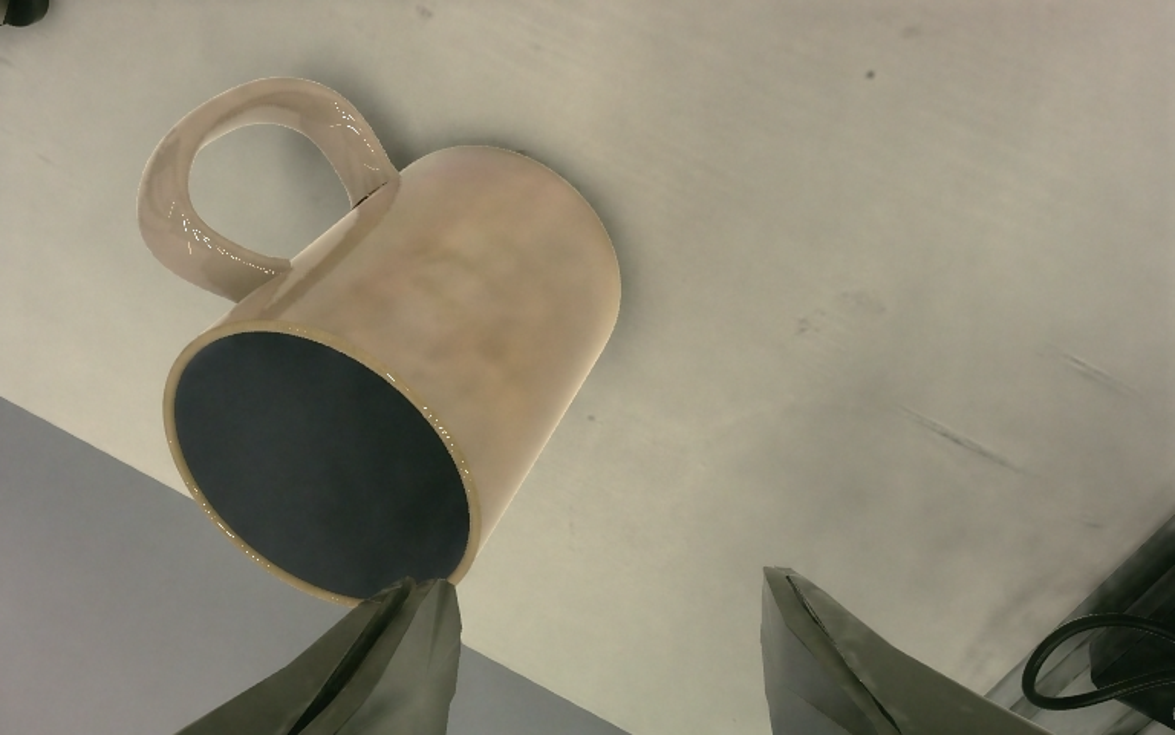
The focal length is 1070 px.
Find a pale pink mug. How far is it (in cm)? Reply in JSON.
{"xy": [410, 460], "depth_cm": 33.1}
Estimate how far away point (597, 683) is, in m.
0.453
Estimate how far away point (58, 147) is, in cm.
39.3
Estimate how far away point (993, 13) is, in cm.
26.6
